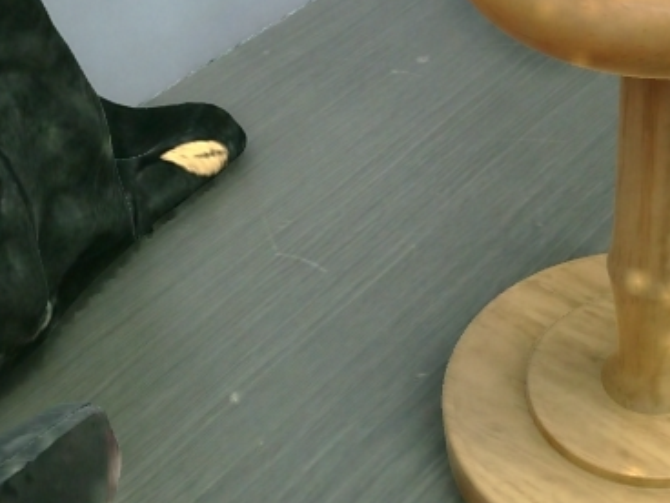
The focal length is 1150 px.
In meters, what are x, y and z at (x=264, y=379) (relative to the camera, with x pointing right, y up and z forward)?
(-0.029, -0.053, 0.480)

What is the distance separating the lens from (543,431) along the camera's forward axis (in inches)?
16.02

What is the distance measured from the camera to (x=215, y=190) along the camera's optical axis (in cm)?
58.5

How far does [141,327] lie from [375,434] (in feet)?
0.415

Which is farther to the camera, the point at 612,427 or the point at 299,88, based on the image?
the point at 299,88

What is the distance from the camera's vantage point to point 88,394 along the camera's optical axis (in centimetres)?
48.9

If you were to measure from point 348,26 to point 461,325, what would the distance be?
0.268m

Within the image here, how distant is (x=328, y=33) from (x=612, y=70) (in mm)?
431

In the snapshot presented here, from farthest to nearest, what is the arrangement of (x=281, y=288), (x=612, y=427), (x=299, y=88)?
1. (x=299, y=88)
2. (x=281, y=288)
3. (x=612, y=427)

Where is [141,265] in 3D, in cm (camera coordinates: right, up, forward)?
(-9.0, -0.6, 54.8)

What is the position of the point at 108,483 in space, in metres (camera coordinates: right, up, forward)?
(-0.029, -0.030, 0.152)

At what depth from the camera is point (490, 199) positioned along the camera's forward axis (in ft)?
1.799

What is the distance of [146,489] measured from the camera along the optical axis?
0.447 metres

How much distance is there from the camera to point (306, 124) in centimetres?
61.8

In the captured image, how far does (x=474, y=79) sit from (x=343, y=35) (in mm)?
97

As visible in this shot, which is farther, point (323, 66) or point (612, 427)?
point (323, 66)

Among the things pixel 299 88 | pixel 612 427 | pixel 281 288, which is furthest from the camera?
pixel 299 88

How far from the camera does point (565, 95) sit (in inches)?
23.85

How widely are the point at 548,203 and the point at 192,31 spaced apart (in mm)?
280

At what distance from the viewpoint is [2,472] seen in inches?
4.76

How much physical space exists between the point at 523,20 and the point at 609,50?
23 mm

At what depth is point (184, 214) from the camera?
0.574m
